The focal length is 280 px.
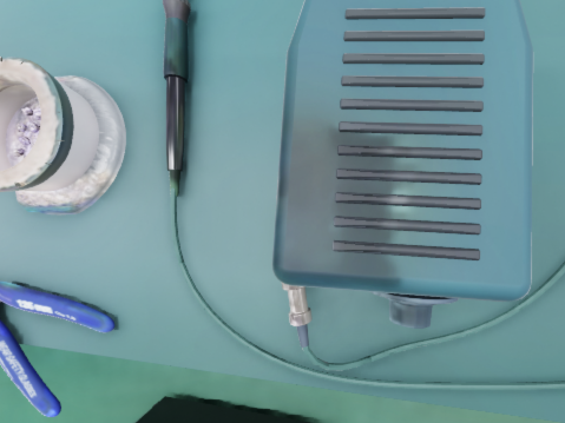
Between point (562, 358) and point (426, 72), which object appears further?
point (562, 358)

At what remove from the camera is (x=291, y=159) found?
0.13 meters

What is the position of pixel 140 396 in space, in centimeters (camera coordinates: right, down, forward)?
(-45.6, 62.4, 104.9)

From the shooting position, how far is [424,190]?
11.7 cm

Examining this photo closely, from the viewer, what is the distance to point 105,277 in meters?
0.26

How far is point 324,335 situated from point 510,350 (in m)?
0.13

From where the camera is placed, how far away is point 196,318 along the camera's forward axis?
0.778 feet

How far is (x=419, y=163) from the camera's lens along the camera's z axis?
118mm

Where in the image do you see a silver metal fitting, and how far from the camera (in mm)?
[300, 315], 168 mm

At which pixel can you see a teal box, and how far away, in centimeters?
(431, 87), 11.9 centimeters

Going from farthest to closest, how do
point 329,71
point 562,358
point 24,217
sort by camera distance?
point 24,217, point 562,358, point 329,71

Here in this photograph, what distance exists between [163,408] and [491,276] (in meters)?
1.08

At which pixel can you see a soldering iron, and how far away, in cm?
[177, 129], 23.7 cm

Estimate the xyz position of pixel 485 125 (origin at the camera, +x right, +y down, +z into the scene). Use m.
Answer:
(0.091, -0.038, 0.112)

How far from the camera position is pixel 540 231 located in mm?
176

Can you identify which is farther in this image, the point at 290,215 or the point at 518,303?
the point at 518,303

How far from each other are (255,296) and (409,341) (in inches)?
4.76

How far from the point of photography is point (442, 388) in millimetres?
183

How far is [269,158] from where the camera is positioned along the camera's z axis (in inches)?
9.09

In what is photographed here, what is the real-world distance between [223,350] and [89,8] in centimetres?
31.8
